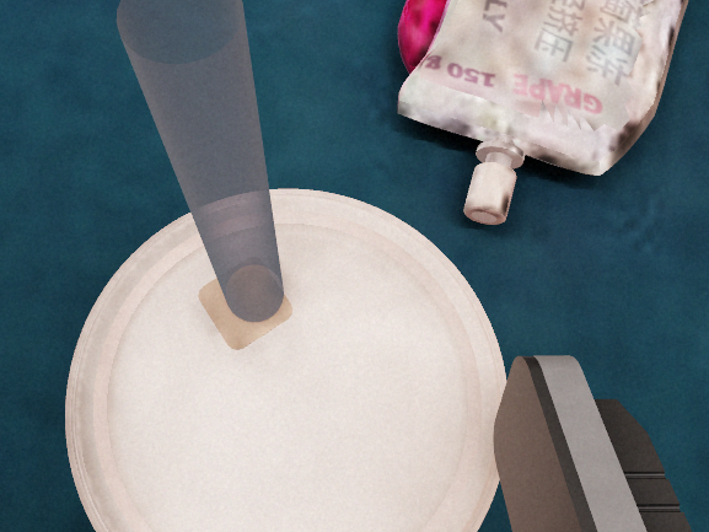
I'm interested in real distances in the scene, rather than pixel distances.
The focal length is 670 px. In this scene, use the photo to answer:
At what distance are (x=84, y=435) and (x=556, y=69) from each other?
20.0 centimetres

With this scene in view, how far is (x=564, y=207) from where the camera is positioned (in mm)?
261

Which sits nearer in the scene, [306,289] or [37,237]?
[306,289]

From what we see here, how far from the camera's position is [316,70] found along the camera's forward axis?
266 mm

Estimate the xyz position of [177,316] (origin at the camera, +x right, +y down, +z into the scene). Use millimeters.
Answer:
(-32, 9, 119)

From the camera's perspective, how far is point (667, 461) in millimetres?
242

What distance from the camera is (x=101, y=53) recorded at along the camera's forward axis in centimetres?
26.0

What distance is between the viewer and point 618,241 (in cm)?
26.0

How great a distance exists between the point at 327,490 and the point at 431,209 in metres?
0.157

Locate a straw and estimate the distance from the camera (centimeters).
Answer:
[203, 123], 6.1 centimeters

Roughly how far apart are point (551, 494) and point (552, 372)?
15mm

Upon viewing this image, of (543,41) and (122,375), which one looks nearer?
(122,375)

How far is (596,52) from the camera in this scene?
245 mm

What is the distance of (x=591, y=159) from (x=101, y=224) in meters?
0.178

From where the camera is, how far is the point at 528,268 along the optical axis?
25.4 centimetres

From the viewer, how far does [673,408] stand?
247mm

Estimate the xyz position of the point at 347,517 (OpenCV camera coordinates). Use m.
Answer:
(-0.001, 0.042, 0.114)
